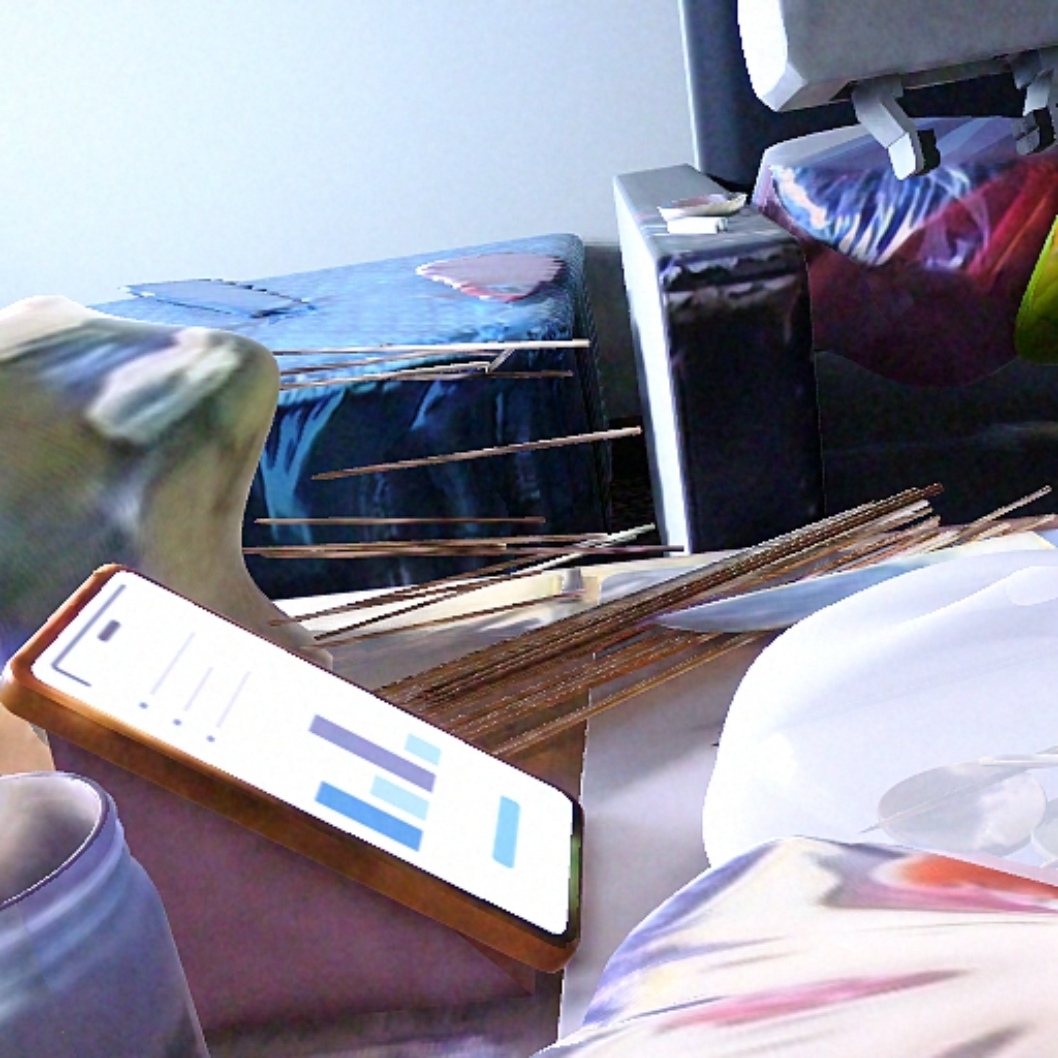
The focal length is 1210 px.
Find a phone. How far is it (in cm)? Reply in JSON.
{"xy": [147, 707], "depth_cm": 32.5}
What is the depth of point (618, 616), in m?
0.524
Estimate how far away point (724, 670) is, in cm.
48.5
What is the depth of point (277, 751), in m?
0.338
